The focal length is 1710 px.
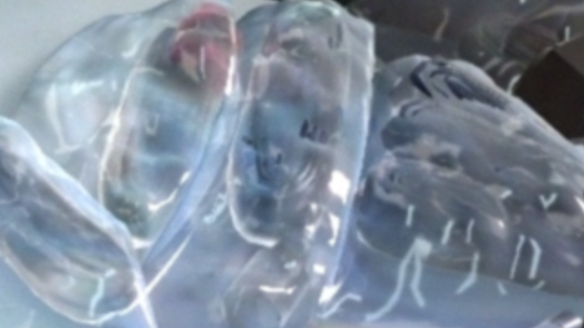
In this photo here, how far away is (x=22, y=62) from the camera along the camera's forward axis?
2.391ft

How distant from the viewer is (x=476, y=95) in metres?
0.674

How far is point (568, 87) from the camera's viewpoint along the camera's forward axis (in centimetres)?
52.2

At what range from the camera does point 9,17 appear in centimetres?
75.7
